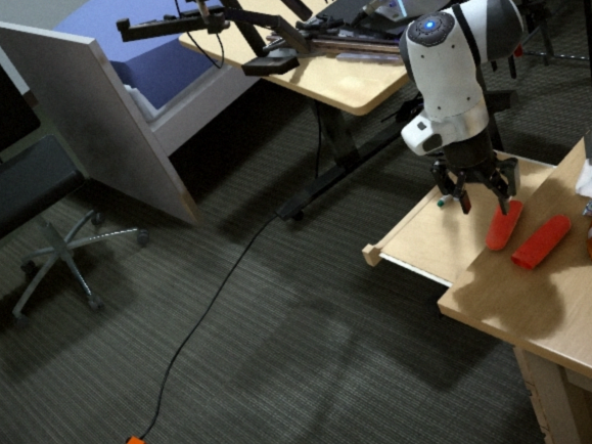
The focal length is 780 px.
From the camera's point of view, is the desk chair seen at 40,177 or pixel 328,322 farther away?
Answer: Looks like the desk chair seen at 40,177.
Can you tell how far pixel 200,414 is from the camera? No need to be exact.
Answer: Close to 2.4 m.
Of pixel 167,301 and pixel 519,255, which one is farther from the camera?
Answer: Pixel 167,301 lies farther out.
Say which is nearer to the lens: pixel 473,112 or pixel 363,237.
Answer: I'd say pixel 473,112.
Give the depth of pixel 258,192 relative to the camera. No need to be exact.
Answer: About 3.1 m from the camera.
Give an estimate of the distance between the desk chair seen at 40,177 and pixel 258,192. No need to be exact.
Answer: I get 0.8 m.
